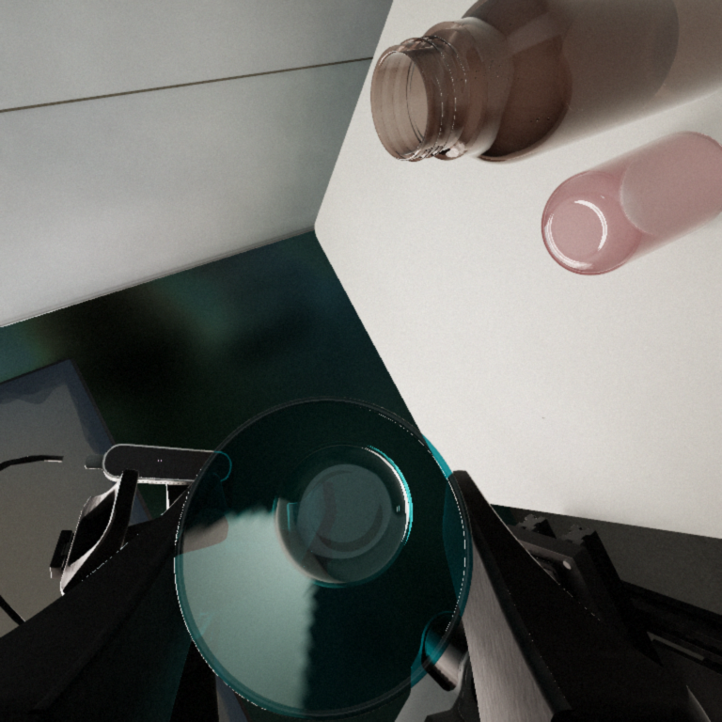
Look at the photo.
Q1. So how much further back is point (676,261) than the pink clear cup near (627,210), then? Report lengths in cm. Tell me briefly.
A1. I'd say 7.9 centimetres.

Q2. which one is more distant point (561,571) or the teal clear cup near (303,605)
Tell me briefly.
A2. My answer is point (561,571).

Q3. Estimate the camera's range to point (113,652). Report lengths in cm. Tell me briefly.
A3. The camera is 7.3 centimetres from point (113,652).

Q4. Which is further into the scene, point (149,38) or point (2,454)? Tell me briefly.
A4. Farther: point (2,454)

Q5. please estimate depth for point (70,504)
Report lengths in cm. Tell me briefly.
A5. Maybe 148.5 centimetres.

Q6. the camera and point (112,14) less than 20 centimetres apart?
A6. No

